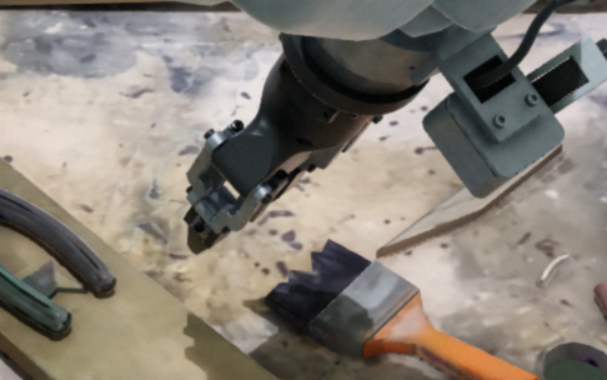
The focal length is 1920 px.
Is the pliers @ 74,249 farther from the camera than the spot at 247,133? -> yes
If you stretched a string from the orange paintbrush @ 349,285 straight to the stained bench @ 597,358, how long would it be? Answer in a sentence. -> The distance of the orange paintbrush @ 349,285 from the stained bench @ 597,358 is about 13.9 centimetres.
Checking: how far is the pliers @ 74,249 from the spot at 461,224? Answer in a sentence. -> distance from the pliers @ 74,249 to the spot at 461,224 is roughly 22.5 centimetres
What's the camera's distance to the stained bench @ 597,358? Answer in a sentence. -> From the viewpoint of this photo, the stained bench @ 597,358 is 103.4 centimetres away.
Camera-to-orange paintbrush @ 349,285 range? Answer in a sentence. -> Relative to the camera, the orange paintbrush @ 349,285 sits at a depth of 104.7 centimetres.
